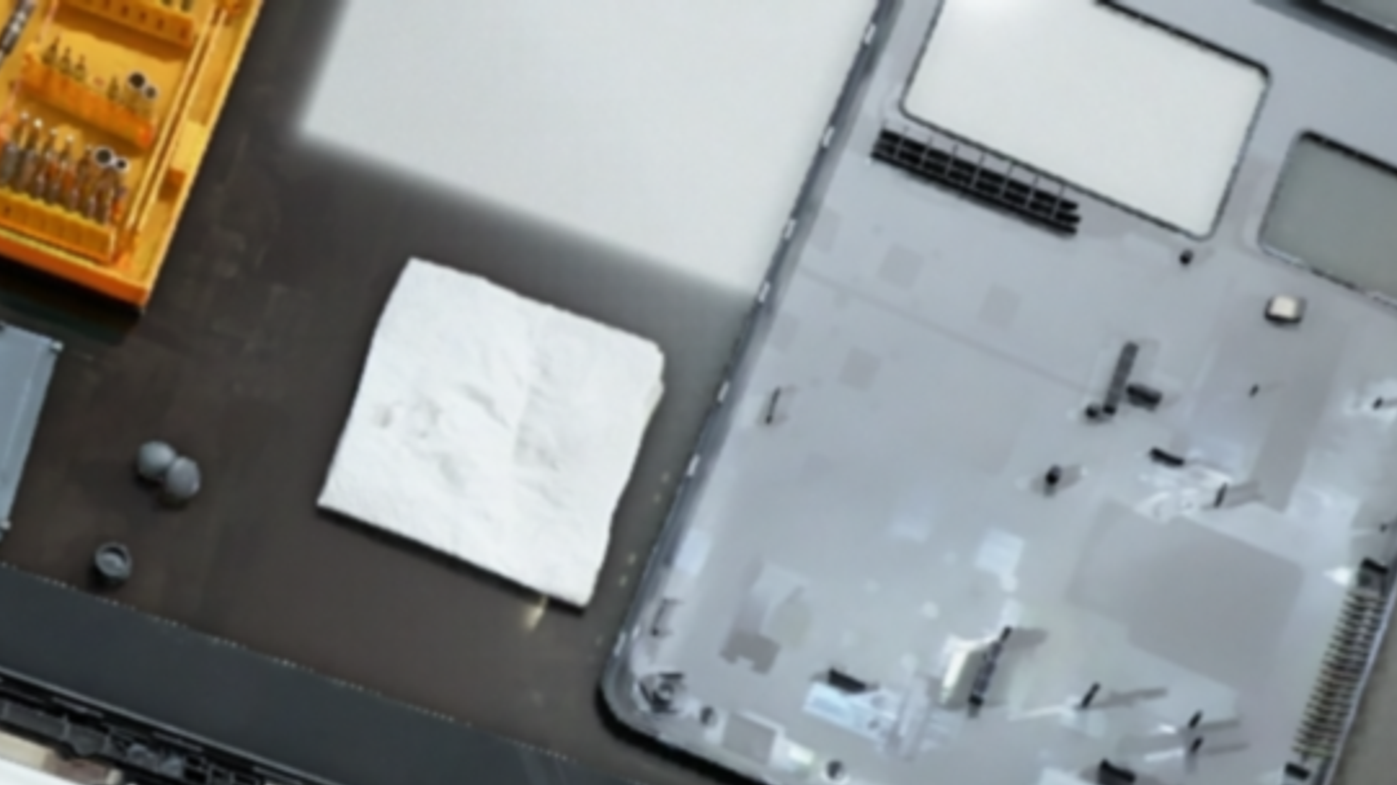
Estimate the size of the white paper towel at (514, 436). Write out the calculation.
True span ~ 9.8 cm
Opposite edges: (362, 379), (626, 478)
Apparent span = sqrt((626 - 362)**2 + (478 - 379)**2) = 282 px
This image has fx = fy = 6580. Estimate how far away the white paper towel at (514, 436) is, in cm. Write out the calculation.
Distance from the camera = focal length * true span / apparent span = 6580 * 9.8 / 282 = 228.7 cm
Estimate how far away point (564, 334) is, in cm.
230.0
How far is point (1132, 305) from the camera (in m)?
2.338
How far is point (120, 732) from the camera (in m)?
2.209
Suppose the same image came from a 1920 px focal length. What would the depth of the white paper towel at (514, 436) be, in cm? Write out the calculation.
Distance from the camera = focal length * true span / apparent span = 1920 * 9.8 / 282 = 66.7 cm
